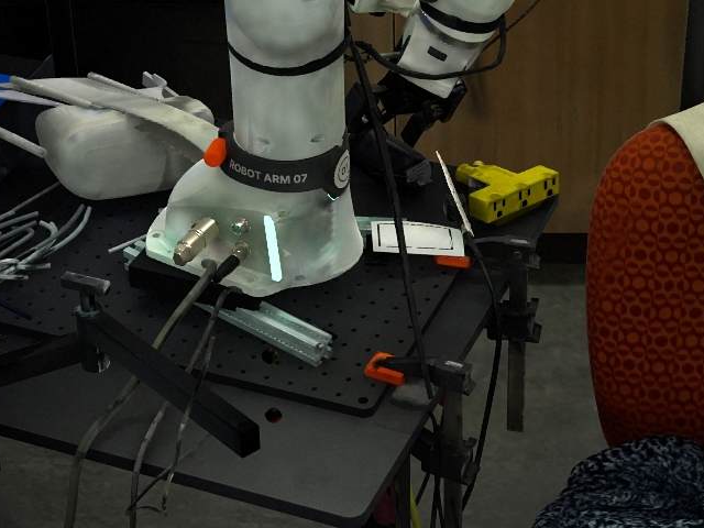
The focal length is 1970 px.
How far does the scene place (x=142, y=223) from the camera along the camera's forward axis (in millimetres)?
2151

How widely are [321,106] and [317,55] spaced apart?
7.1 centimetres

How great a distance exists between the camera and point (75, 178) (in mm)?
2134

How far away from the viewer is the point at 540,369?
3.16 meters

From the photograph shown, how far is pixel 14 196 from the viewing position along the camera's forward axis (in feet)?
7.30

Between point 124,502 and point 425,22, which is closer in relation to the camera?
point 425,22

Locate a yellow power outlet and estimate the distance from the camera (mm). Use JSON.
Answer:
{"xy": [525, 194], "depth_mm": 2151}

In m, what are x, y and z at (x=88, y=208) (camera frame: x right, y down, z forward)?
(-0.287, -0.060, 2.144)

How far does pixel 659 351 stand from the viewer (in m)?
1.98

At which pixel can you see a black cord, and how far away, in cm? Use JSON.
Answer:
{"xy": [495, 310], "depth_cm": 203.2}

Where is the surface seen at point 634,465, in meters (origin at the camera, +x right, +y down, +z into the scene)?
(0.284, 0.203, 1.982)

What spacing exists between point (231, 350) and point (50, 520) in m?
1.02

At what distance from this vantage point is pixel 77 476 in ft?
6.05

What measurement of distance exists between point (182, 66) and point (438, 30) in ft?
3.59

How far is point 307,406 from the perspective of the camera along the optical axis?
6.238ft

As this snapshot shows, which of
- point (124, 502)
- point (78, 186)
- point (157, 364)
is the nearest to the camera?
point (157, 364)

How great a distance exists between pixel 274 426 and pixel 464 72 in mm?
438

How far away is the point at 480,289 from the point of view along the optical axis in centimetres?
205.6

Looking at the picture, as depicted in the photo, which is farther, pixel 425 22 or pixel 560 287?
pixel 560 287
